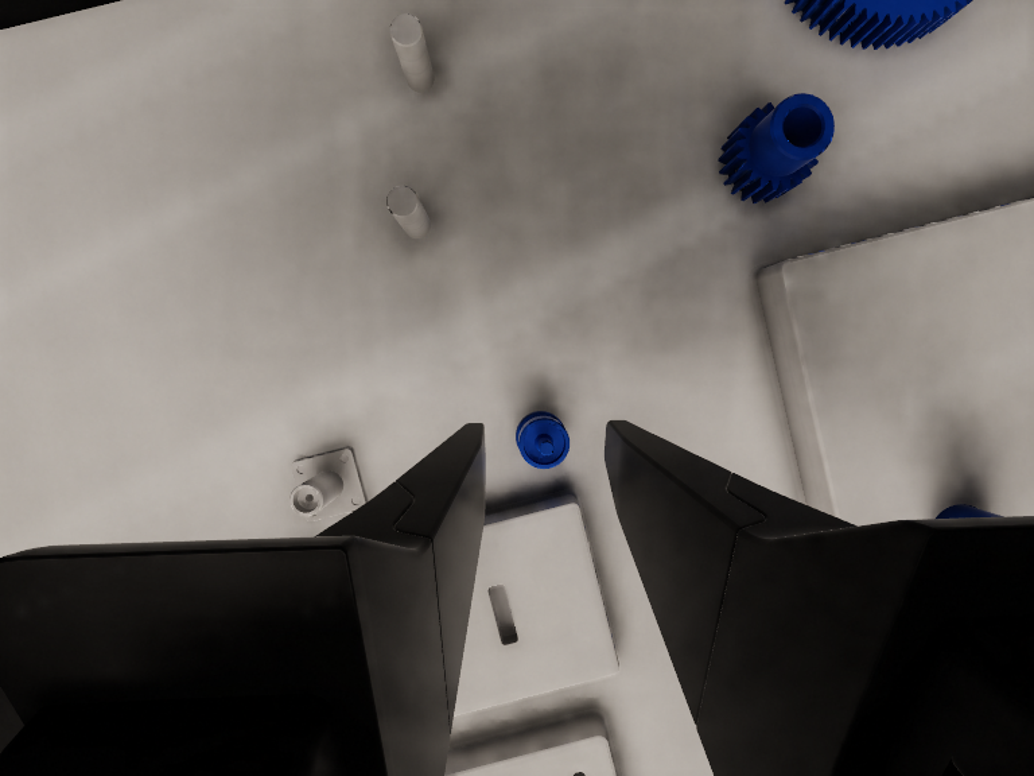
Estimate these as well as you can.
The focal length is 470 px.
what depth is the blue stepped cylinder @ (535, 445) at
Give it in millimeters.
121mm
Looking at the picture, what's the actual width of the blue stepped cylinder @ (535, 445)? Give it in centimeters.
1.3cm
